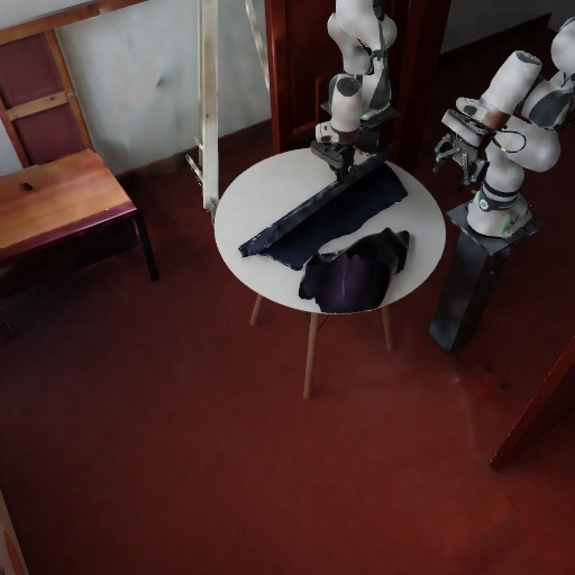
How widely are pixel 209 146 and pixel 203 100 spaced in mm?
225

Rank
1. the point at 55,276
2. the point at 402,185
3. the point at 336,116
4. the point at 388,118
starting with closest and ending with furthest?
the point at 336,116 → the point at 402,185 → the point at 388,118 → the point at 55,276

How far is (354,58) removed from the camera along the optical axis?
222.0 cm

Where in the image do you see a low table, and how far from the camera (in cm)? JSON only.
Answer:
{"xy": [58, 218], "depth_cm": 249.8}

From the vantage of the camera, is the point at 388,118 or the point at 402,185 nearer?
the point at 402,185

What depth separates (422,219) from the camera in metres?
2.088

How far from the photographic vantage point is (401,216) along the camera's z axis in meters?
2.098

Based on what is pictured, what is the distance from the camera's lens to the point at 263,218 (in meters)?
2.091

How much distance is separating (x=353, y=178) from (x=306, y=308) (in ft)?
1.705

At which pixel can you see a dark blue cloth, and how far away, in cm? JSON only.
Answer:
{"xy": [352, 203], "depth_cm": 213.2}

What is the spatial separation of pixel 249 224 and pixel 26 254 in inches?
38.66

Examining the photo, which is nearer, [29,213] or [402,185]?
[402,185]

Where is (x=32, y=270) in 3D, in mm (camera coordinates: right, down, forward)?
(-1074, -73, 2502)

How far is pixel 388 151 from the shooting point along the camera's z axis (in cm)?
210.4

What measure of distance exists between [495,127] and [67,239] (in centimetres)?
174.4

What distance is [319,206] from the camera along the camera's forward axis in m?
2.013

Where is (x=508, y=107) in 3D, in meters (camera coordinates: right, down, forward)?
(0.531, -0.434, 1.432)

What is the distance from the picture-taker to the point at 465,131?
143.5 centimetres

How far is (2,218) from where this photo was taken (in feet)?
8.196
